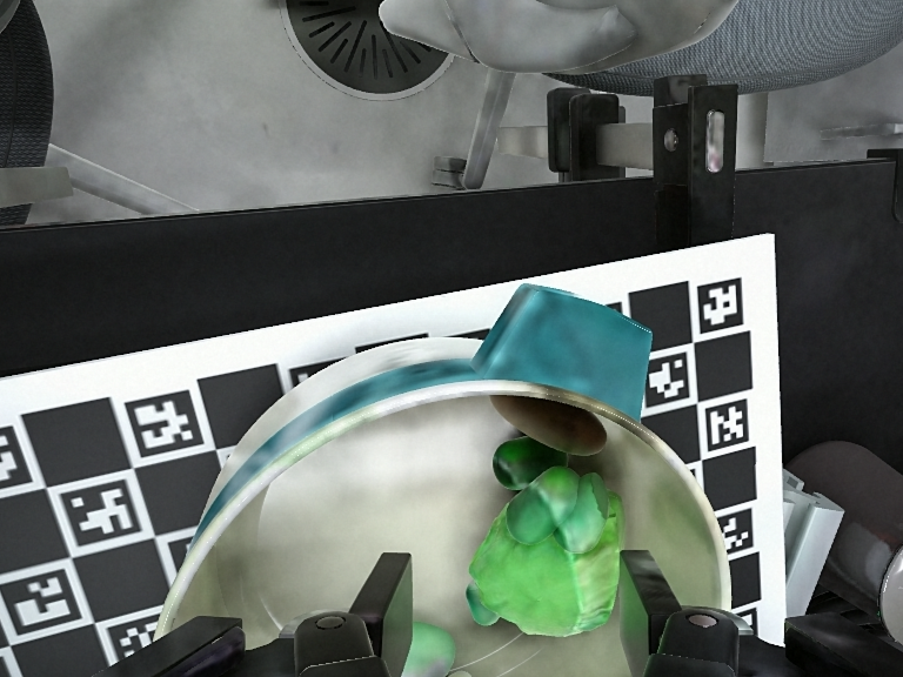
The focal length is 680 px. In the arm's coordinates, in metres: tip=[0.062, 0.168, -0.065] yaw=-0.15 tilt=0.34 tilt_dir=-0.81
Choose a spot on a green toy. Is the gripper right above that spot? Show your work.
Green toy: at (564, 590)
Where the gripper would land: (494, 547)
Error right in the picture: about 0.015 m
Error up in the picture: about -0.007 m
Picture right, in the arm's axes = (cos(yaw), sin(yaw)) = (cos(-0.15), sin(-0.15)) = (0.989, -0.149)
Picture up, in the arm's axes = (-sin(yaw), cos(yaw)) = (0.149, 0.989)
Move = error right * picture right + error up * picture up = 0.015 * (0.989, -0.149) + (-0.007) * (0.149, 0.989) = (0.014, -0.009) m
New position = tip + move = (0.062, 0.168) + (0.014, -0.009) = (0.076, 0.159) m
Distance to move = sqrt(0.014^2 + (-0.009)^2) = 0.017 m
Lined up (within 0.02 m)? 0.017 < 0.02, so yes
